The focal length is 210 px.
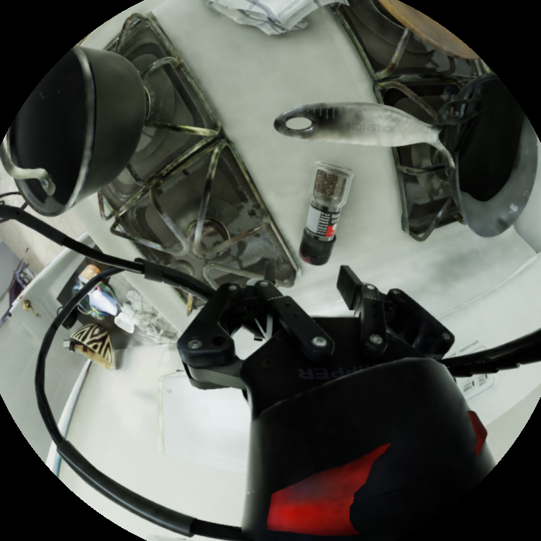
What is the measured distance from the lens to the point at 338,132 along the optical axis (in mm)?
94

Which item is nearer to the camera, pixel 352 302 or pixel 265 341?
pixel 352 302

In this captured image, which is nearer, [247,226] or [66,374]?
[247,226]

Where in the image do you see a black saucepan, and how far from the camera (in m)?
(124,106), 0.096 m

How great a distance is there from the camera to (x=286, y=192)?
230 millimetres

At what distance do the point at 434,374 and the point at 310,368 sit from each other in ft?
0.148

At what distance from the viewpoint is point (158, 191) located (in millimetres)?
247

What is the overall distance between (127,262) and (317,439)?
0.106 metres

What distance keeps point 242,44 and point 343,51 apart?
0.105 metres

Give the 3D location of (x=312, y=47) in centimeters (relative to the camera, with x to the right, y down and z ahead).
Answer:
(4.3, -22.9, 11.7)

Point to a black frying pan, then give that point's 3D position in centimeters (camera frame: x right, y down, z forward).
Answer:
(336, 126), at (3.7, -8.1, 9.2)

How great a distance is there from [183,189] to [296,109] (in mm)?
212

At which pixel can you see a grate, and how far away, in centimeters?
(219,147), 17.4 centimeters

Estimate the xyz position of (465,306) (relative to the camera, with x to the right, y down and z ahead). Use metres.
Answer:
(0.237, 0.045, 0.168)

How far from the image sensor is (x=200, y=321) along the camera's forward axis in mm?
87

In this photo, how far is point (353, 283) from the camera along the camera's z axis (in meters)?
0.137

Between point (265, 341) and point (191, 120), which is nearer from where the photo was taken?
point (191, 120)

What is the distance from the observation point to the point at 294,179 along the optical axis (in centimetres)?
22.0

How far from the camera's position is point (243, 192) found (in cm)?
25.0

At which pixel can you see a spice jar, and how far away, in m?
(313, 244), 0.229 m

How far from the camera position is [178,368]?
0.352 meters
